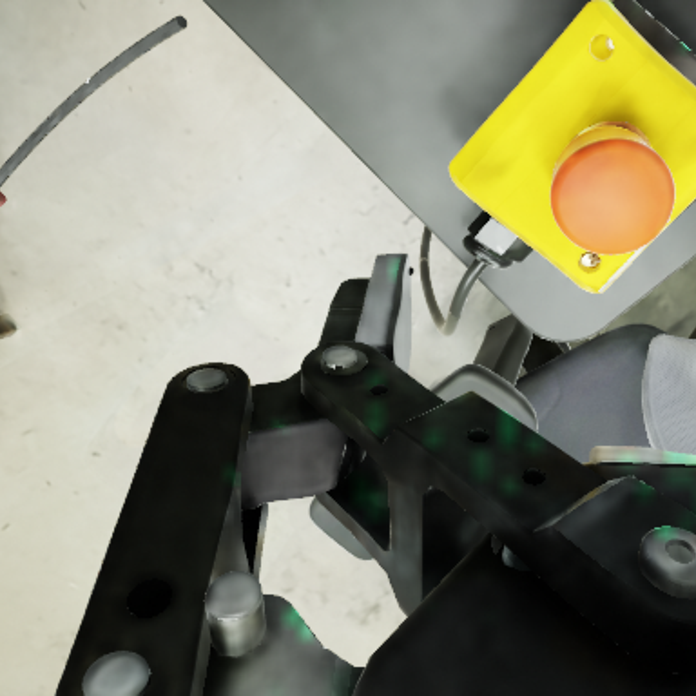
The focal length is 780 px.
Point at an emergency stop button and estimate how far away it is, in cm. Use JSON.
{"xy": [615, 196], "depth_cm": 23.2}
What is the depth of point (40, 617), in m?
1.56
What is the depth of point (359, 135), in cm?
33.1
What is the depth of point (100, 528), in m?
1.46
